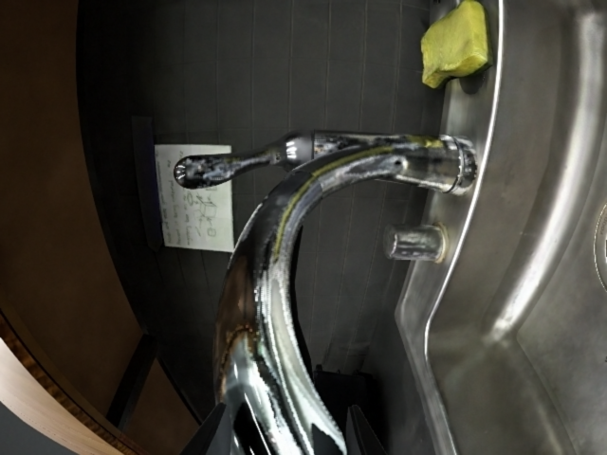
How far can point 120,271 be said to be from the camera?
48.5cm

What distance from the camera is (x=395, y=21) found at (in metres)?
0.281

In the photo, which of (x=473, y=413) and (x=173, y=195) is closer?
(x=473, y=413)

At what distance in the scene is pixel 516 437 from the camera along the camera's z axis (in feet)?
0.596

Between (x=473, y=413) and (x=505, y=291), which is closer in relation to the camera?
(x=473, y=413)

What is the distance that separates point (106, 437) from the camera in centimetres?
29.9

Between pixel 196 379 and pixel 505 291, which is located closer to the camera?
pixel 505 291

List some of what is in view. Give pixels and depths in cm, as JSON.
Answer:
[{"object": "yellow sponge", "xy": [452, 36], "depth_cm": 19.2}, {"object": "faucet spout", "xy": [291, 408], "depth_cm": 7.1}]

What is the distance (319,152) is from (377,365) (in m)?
0.461

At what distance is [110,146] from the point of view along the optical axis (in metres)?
0.353

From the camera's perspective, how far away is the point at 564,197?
20.9 centimetres

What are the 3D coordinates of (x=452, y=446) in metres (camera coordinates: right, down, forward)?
(0.159, 0.234, 0.196)

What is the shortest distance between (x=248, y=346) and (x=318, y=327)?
485 mm

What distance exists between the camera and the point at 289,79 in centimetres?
32.4

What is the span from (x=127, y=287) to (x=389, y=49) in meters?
0.652

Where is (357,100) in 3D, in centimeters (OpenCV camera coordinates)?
(7.2, -17.1, 33.7)

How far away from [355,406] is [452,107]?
0.307 metres

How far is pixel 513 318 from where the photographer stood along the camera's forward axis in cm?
28.6
